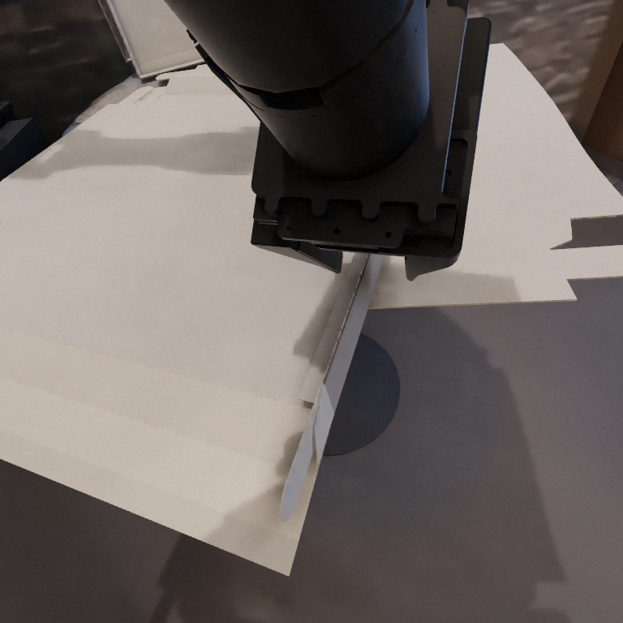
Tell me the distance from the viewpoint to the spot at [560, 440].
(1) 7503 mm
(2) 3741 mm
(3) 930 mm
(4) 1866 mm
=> 3
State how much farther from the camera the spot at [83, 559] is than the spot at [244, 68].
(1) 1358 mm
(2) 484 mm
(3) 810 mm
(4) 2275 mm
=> 3
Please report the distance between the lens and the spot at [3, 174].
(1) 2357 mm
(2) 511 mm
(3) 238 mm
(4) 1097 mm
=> 2
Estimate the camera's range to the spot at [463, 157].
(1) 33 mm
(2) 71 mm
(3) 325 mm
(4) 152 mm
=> 4
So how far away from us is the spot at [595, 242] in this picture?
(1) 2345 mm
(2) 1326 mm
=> 2
